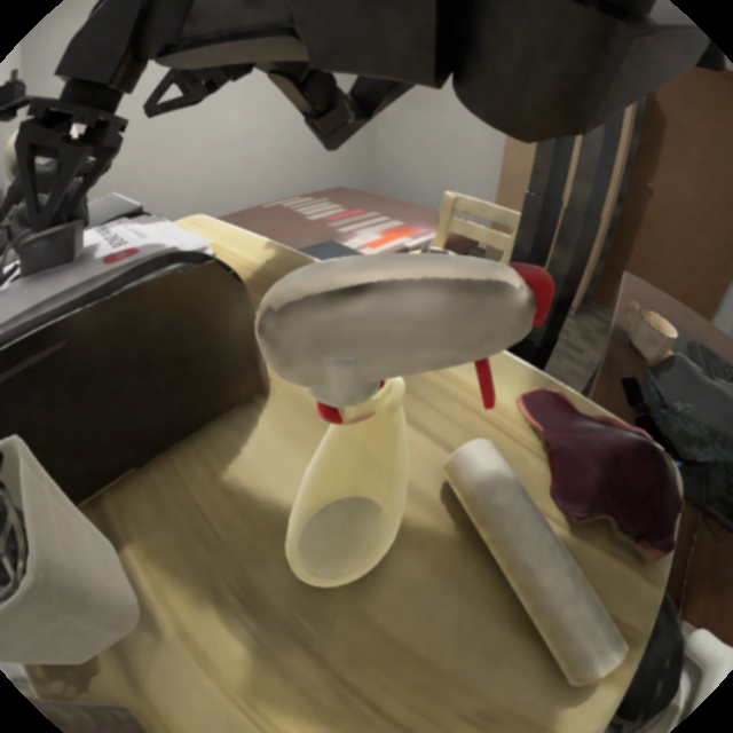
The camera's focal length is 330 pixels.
Query: dist the yellow spray bottle at pixel x=368, y=517 to the off-white storage box at pixel x=64, y=566 in centimeters? Leave out the unit.
Result: 15.9
Query: Camera-to-cream chair at pixel x=489, y=235 range in centimeters? Leave out the unit.
Result: 113.7
Query: Camera-wise, the spot at x=239, y=269 or the off-white storage box at pixel x=64, y=566, which is closer?
Result: off-white storage box at pixel x=64, y=566
Query: Tell me how far into the scene the yellow spray bottle at pixel x=368, y=517 sits, measured from the camera. Measure in centimeters. Leave out the unit.
Result: 13.0
Query: So how far away from us is the spot at x=506, y=693 in this picture in centimeters? Leave out the unit.
Result: 11.9
Query: At what distance from the camera does the spot at x=692, y=391 appear in centimeters? Leave out the unit.
Result: 35.4
Query: Would you say the spot at x=426, y=247 sits under 70 centimetres away from the camera?
Result: No
